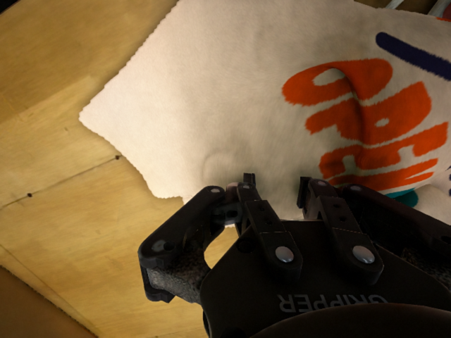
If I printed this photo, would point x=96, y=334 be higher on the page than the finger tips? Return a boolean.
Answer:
False
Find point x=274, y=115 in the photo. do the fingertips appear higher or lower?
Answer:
Lower
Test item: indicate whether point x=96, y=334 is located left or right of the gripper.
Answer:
left
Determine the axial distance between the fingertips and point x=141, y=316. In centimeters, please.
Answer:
4
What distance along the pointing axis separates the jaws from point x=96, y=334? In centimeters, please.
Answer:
4
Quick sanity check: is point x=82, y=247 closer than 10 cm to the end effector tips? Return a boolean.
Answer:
False
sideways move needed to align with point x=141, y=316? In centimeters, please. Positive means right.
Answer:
-17
